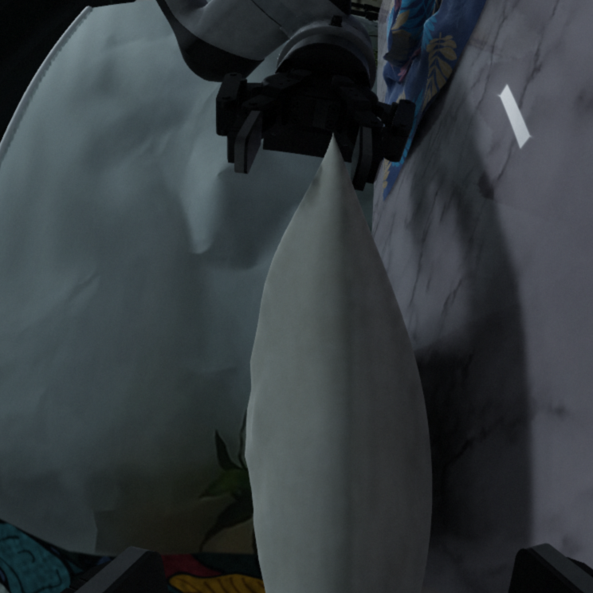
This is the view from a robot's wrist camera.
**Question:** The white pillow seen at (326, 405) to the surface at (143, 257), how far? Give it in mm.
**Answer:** 715 millimetres

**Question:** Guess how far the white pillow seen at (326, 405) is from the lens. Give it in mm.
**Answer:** 109 millimetres

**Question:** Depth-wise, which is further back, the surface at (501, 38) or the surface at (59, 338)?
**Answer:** the surface at (59, 338)

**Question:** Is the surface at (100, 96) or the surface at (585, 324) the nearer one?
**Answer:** the surface at (585, 324)

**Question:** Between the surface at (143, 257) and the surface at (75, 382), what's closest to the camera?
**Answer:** the surface at (75, 382)

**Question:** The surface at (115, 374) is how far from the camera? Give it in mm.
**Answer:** 610 millimetres

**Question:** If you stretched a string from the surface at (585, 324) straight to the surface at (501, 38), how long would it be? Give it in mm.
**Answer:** 208 millimetres

